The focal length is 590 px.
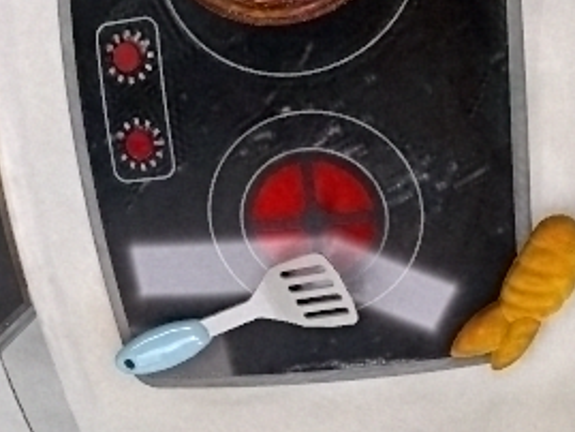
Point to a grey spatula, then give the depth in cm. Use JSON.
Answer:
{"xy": [146, 347], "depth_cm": 26.9}

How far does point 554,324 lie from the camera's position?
0.257 metres

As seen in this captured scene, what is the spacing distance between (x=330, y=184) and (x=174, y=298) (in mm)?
91

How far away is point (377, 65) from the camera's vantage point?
225 millimetres

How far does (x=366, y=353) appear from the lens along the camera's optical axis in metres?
0.267

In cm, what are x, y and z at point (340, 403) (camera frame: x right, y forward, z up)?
(2.3, 28.3, -9.2)

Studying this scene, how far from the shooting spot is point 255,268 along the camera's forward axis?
0.260m

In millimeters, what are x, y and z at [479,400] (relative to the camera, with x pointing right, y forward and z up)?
(90, 275, -94)

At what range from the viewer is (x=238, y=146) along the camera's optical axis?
243 mm

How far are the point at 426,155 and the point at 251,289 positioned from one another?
0.097 metres

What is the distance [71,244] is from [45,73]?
79mm

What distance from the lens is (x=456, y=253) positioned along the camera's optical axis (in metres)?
0.246

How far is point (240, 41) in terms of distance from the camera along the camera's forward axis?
0.229 m

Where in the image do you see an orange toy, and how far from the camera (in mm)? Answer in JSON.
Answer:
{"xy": [556, 251], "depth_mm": 228}

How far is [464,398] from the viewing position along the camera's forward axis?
0.275 metres

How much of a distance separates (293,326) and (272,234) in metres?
0.045
